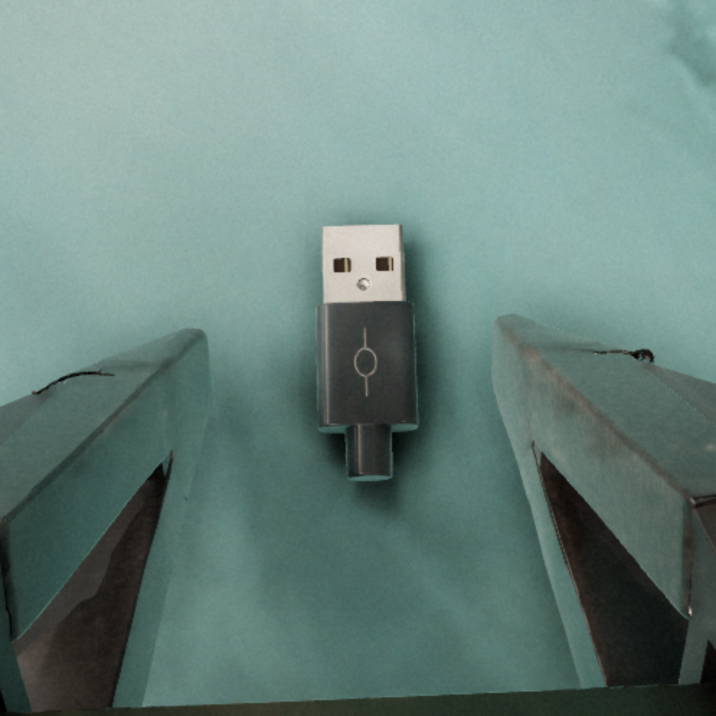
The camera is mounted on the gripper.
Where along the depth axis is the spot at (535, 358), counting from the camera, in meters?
0.140m
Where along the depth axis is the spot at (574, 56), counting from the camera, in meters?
0.188m
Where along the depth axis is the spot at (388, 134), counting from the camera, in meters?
0.185m
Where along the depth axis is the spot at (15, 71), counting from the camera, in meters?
0.188m
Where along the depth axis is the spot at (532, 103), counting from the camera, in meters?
0.186m
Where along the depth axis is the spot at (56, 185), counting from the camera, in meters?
0.184m
